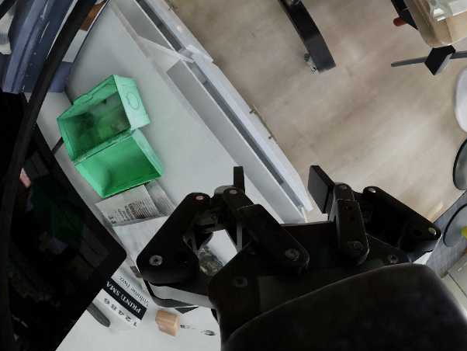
Aligning the fingers with pixel (x=198, y=130), as seen in the wrist camera, takes a vertical move of seven millimetres up.
In the camera picture, the jaws need to travel toward the printed paper at (x=135, y=210) by going down.
Centering the claw on pixel (x=217, y=263) means moving it sixty-six millimetres left and two hundred sixteen millimetres down.
For the fingertips to be even with pixel (x=198, y=130), the arm must advance one hundred thirty-four millimetres.
